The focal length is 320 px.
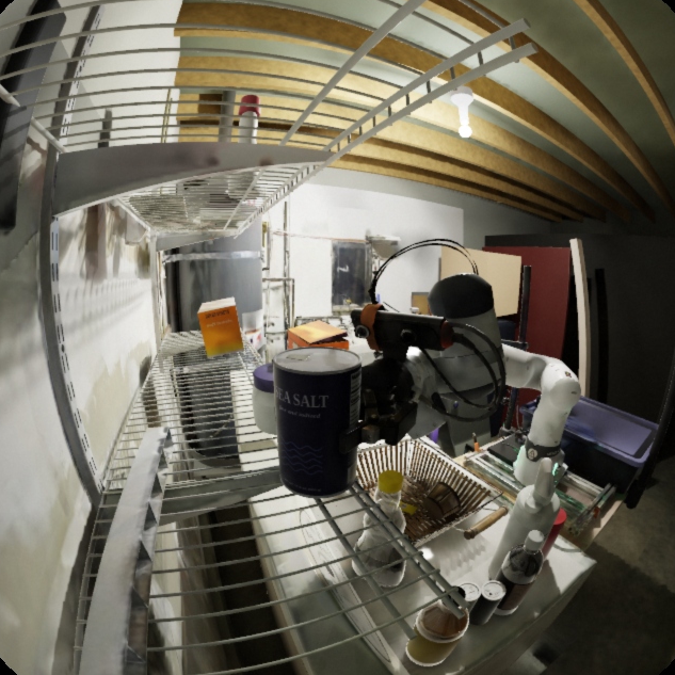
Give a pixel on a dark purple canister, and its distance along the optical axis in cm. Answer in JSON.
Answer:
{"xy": [307, 390], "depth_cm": 26.8}

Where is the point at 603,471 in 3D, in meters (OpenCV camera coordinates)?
(0.926, 0.471, 0.784)

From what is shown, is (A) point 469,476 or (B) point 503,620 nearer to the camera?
(B) point 503,620

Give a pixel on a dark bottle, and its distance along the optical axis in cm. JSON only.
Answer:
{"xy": [523, 577], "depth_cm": 33.0}

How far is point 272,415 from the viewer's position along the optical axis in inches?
16.98

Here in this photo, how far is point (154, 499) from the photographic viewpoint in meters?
0.278

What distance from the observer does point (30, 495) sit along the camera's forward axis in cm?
15.1

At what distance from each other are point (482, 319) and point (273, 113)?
1.884 m

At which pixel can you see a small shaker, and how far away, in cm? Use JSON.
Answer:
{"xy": [492, 588], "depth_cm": 35.2}

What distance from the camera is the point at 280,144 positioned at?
30.3 centimetres

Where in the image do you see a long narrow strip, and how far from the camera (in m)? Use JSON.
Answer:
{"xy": [127, 609], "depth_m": 0.124}

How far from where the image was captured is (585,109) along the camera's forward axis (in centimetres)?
99.5

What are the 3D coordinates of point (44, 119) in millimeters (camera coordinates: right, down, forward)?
(-283, -209, 164)

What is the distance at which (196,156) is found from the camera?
26.4 centimetres

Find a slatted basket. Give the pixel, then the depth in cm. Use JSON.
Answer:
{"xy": [479, 528], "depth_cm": 44.7}

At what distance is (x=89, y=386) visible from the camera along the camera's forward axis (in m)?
0.348

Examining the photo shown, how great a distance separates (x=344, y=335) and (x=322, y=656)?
1.015 metres

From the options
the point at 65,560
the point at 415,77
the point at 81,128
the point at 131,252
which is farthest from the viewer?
the point at 415,77

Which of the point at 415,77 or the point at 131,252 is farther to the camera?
the point at 415,77

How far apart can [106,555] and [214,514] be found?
5.651 ft

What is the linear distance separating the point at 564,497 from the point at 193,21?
2.090m

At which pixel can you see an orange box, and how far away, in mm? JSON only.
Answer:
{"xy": [224, 336], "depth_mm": 809}

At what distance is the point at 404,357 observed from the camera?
16.31 inches
